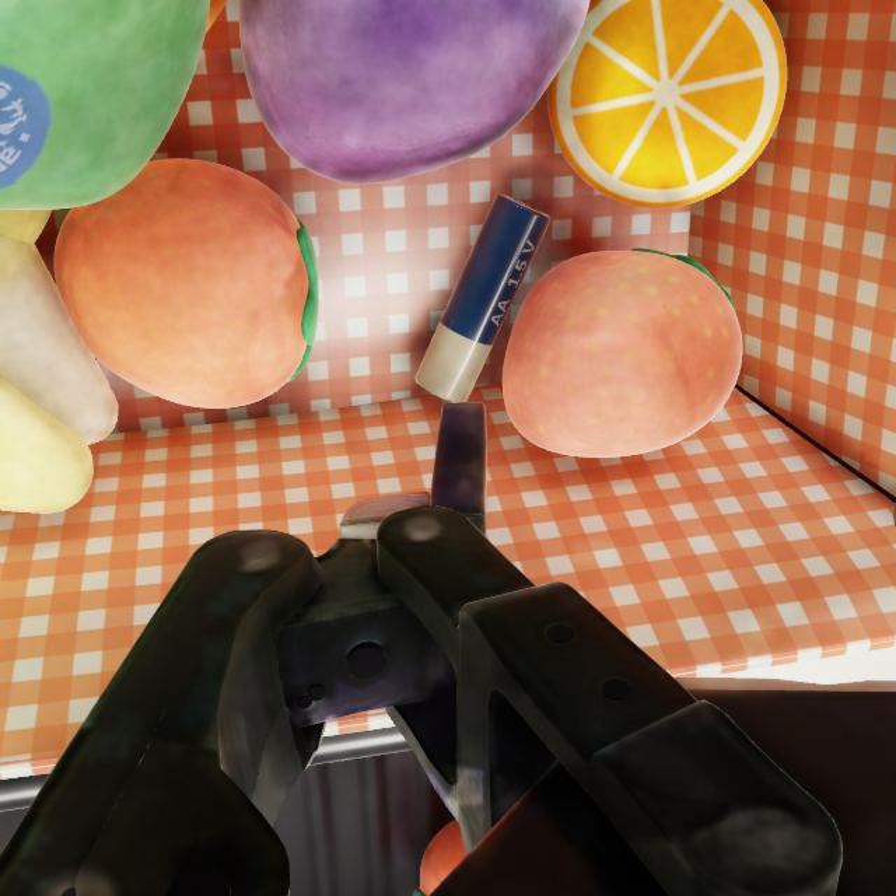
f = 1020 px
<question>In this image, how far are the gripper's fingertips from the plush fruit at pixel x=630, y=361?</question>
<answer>Roughly 1.3 inches.</answer>
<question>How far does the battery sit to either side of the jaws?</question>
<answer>1.2 inches to the left.</answer>
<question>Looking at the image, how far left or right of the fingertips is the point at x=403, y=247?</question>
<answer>2.1 inches to the left.</answer>
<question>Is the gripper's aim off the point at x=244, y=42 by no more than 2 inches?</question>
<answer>No.</answer>
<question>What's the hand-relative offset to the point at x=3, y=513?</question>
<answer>5.4 inches to the left; 1.4 inches down; 1.4 inches forward.</answer>
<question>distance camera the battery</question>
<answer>Roughly 9.4 inches.</answer>
